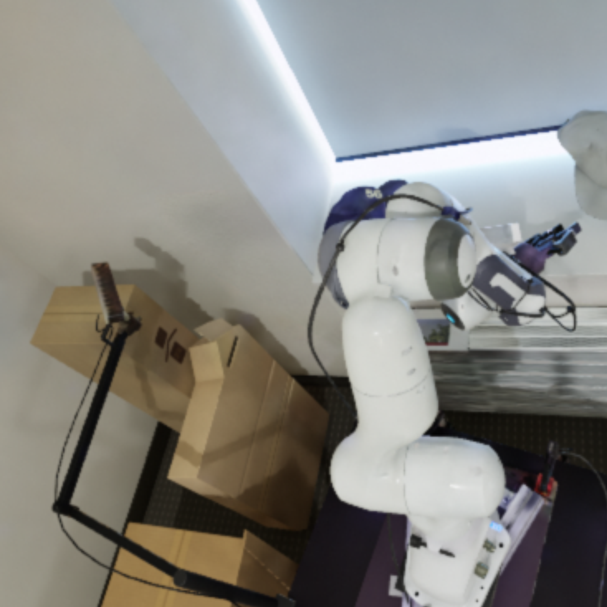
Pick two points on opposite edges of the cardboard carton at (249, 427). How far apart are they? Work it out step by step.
True size: about 45.7 cm
Edges: (234, 510), (265, 350)
Size in the image = sqrt((265 - 234)^2 + (510 - 350)^2) = 163 px
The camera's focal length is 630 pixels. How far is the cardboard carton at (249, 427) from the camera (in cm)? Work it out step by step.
Distance from the camera = focal length * true size / size in the image = 630 * 45.7 / 163 = 176.6 cm
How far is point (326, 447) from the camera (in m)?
2.229
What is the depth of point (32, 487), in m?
1.885
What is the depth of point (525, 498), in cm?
118.5
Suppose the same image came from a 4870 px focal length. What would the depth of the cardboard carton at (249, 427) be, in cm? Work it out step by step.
Distance from the camera = focal length * true size / size in the image = 4870 * 45.7 / 163 = 1365.4 cm
